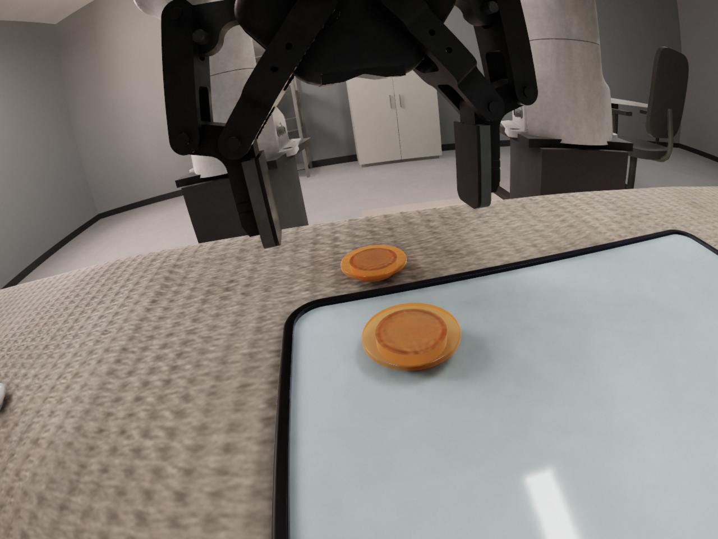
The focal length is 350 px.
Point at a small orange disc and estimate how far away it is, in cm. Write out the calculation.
Location: (386, 260)
Opposite edges: (341, 263), (405, 263)
Size in pixels = 405 - 341 = 64 px
Physical size ≈ 2.9 cm
Depth = focal length · physical size / size in pixels = 350 · 2.9 / 64 = 15.9 cm
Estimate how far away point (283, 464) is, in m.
0.072
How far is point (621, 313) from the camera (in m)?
0.100
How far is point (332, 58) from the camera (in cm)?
10.5
